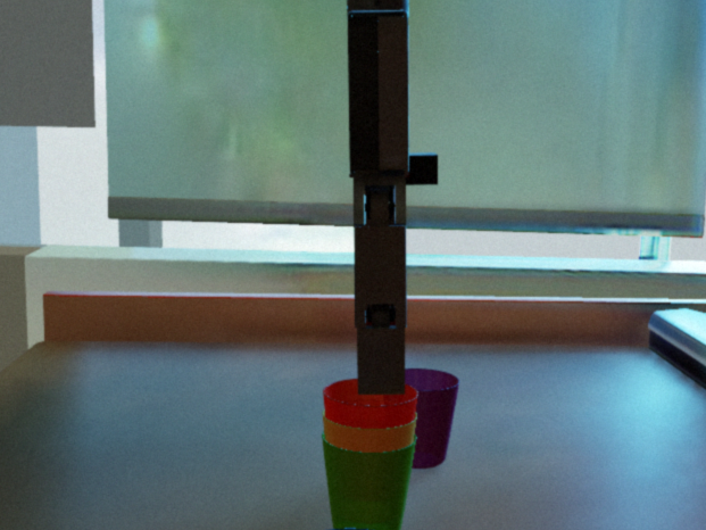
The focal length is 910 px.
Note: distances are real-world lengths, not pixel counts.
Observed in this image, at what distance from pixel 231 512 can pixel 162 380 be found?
0.414m

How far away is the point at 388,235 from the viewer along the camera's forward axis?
0.642 meters

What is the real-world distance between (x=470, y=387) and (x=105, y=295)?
0.576m

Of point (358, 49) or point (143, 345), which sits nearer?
point (358, 49)

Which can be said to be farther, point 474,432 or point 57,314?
point 57,314

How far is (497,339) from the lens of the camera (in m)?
1.417

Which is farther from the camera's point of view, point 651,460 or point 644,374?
point 644,374

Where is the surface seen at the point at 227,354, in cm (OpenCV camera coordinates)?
(-18.0, 12.8, 131.5)

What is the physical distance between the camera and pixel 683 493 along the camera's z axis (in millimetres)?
860

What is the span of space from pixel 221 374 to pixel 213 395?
0.089m

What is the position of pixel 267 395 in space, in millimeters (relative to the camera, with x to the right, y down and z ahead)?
(-105, 161, 1129)

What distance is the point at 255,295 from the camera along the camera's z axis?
4.620 ft

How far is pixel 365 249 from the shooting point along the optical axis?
2.111 ft

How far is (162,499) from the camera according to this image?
2.692ft

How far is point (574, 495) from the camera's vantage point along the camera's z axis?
2.786 ft

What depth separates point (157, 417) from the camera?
1.037 m

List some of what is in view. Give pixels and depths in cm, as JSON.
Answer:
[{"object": "green plastic cup", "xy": [370, 480], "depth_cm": 71.6}]

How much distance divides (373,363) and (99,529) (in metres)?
0.292
